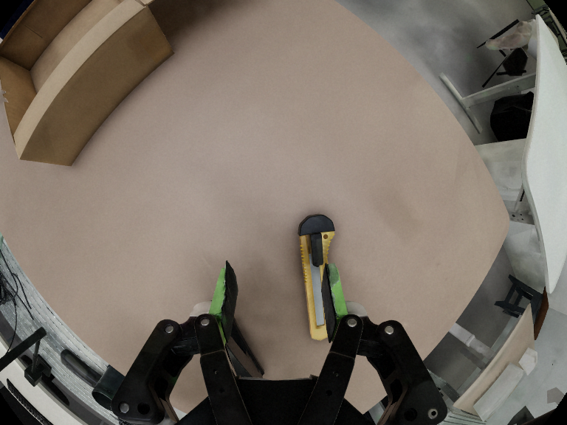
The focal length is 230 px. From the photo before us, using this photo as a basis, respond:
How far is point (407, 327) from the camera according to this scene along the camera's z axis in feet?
0.87

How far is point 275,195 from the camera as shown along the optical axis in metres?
0.23

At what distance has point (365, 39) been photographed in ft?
0.72

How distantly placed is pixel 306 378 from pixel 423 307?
272 mm

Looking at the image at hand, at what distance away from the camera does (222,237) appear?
0.23m

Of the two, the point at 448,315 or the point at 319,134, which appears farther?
the point at 448,315

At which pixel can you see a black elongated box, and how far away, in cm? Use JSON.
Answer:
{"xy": [65, 356], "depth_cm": 31.7}

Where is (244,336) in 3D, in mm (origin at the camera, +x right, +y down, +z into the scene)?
(-45, 143, 239)

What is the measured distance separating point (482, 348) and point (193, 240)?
1.38 meters

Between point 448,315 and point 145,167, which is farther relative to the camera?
point 448,315

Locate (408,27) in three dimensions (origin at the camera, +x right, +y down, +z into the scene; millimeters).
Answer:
(877, -1297, 1084)

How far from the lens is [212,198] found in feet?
0.72

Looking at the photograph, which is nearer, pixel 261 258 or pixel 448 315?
pixel 261 258

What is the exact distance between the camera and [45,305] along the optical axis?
1.082 feet

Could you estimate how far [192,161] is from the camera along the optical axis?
0.702 feet

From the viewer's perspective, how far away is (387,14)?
1.06m

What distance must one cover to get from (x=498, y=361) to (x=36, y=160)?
1.56m

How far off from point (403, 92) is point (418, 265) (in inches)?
8.57
